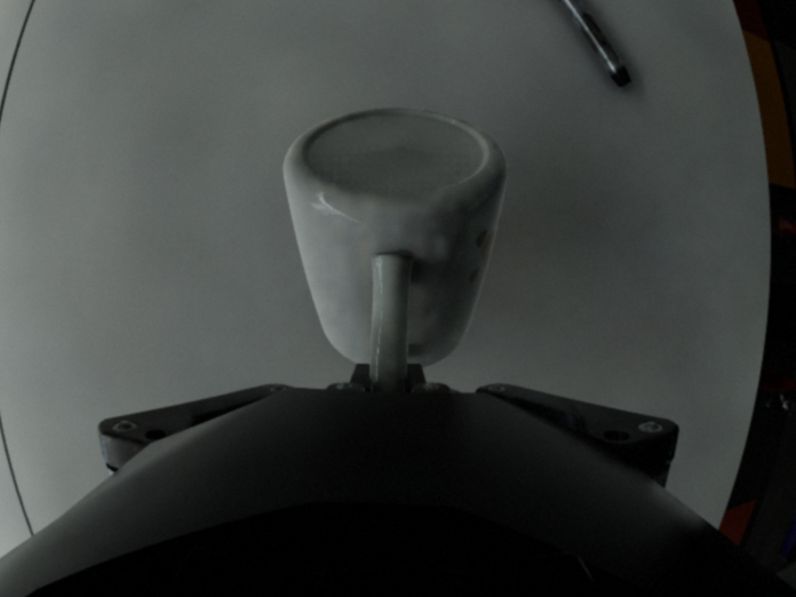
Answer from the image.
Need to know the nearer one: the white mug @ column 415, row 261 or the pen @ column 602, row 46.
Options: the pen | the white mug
the white mug
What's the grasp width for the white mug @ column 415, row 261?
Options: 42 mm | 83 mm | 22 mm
83 mm
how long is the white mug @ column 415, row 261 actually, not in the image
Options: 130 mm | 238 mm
130 mm
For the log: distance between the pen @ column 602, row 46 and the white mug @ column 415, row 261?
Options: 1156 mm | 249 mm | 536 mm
249 mm
